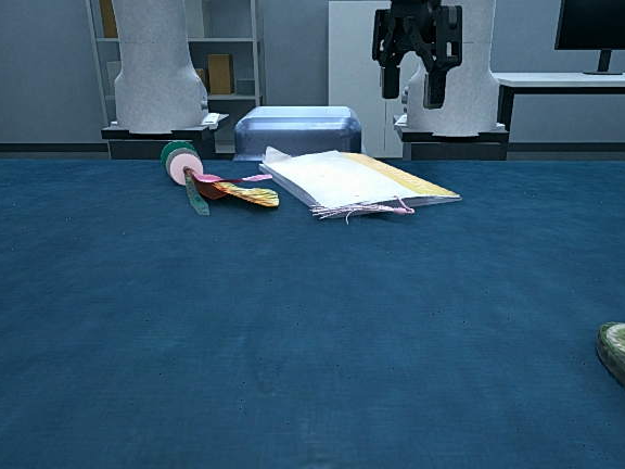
The booklet at (x=304, y=179) and pixel (x=148, y=139) are 43.1 cm apart.
The 3D distance between pixel (x=282, y=229) and pixel (x=77, y=280) comes to 16.1 cm.
Looking at the booklet at (x=304, y=179) and pixel (x=445, y=283), the one further back is the booklet at (x=304, y=179).
Of pixel (x=224, y=199) and pixel (x=462, y=357), nearest the camera position is pixel (x=462, y=357).
Between pixel (x=282, y=229) and pixel (x=148, y=139), the one closer to the camera is pixel (x=282, y=229).
